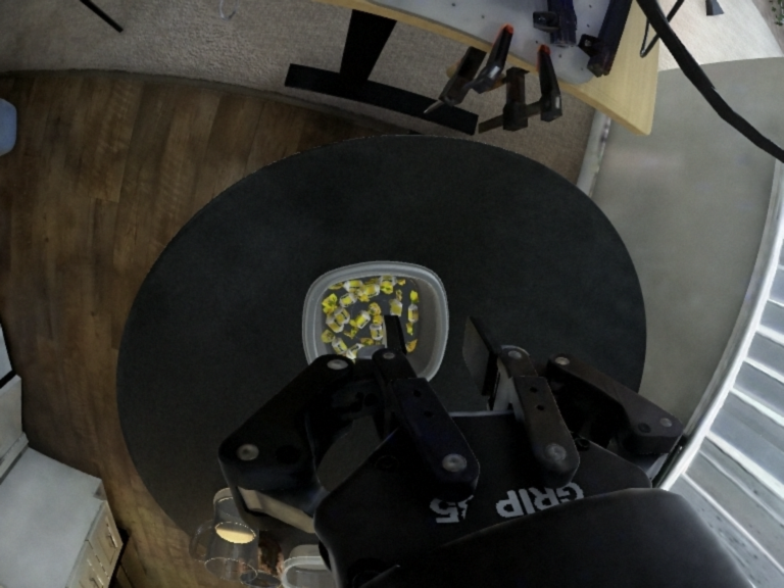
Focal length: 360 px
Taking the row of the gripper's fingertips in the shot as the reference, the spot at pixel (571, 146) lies above it.
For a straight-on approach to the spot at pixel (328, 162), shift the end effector 7.8 centimetres left and 8.9 centimetres up.
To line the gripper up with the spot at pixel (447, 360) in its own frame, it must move 19.2 centimetres down.
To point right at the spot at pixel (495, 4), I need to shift 12.9 centimetres right and 30.9 centimetres up.
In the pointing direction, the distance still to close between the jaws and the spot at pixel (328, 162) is 28.1 centimetres.
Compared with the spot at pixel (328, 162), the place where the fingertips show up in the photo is lower.
